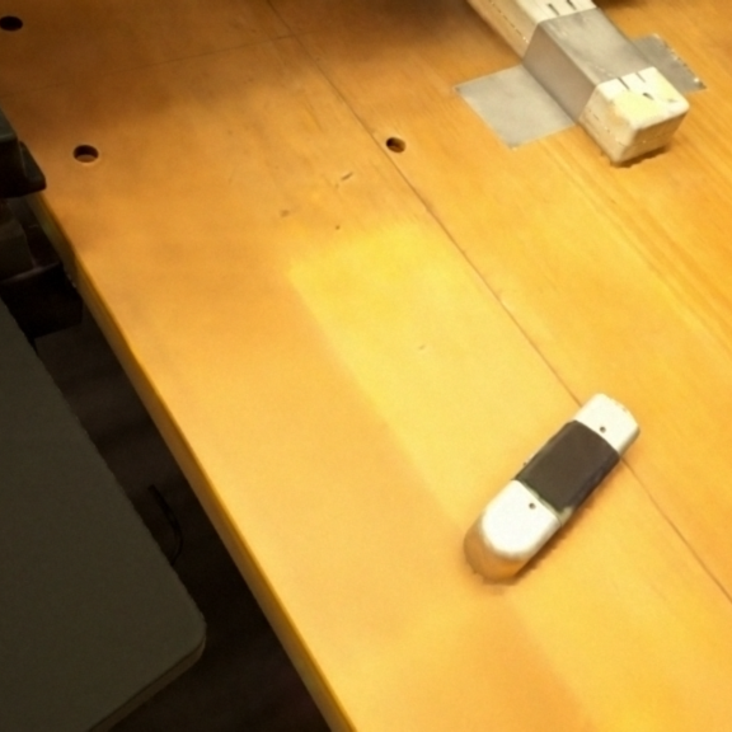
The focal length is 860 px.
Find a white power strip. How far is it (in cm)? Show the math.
Position in the image: (656, 112)
Opposite edges: (598, 146), (667, 81)
Size in the image = √((667 − 598)² + (146 − 81)²) = 95 px
Real size ≈ 4.8 cm
Depth = focal length × real size / size in the image = 860 × 4.8 / 95 = 43.5 cm
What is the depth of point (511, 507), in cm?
28.9
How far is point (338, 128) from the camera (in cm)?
39.3
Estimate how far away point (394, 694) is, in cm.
27.1
